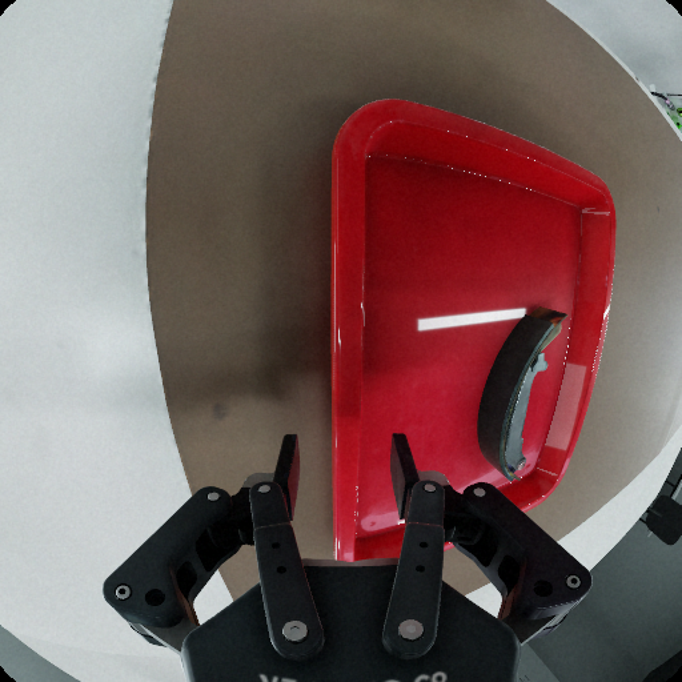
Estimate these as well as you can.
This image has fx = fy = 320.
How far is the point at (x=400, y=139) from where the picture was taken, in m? 0.149 meters
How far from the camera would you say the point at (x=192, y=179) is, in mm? 142 millimeters
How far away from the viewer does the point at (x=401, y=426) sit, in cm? 22.0 centimeters
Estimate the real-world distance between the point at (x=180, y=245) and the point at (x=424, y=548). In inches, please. 6.6 inches
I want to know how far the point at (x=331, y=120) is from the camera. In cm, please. 15.4 centimeters
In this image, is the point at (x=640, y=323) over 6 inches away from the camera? yes
